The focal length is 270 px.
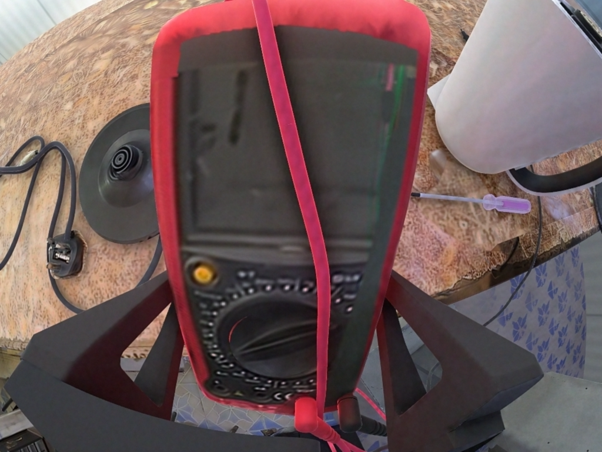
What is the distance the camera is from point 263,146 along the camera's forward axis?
6.5cm

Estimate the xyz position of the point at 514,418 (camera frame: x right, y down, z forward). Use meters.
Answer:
(0.448, 0.404, 0.327)

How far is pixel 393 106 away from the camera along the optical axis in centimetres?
6.2

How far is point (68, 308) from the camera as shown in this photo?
0.20 metres

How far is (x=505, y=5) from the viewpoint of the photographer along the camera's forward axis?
98 millimetres

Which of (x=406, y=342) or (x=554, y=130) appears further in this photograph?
(x=406, y=342)

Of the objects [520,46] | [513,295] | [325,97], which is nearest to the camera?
[325,97]

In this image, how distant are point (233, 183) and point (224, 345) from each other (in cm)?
6.0

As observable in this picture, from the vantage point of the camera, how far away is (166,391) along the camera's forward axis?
78 millimetres

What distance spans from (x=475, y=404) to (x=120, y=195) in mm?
283

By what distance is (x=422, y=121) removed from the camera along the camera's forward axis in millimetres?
66

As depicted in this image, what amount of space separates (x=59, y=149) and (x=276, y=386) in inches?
14.19

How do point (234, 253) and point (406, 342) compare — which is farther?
point (406, 342)

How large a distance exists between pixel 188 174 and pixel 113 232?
8.20 inches

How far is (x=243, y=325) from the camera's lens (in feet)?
0.28

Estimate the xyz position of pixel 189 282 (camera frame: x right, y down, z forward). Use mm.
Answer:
(-36, 18, 80)

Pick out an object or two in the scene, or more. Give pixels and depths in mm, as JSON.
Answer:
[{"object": "purple screwdriver", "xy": [506, 205], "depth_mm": 238}, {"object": "black power cord", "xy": [72, 253], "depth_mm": 206}]

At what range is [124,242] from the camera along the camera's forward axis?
0.699ft
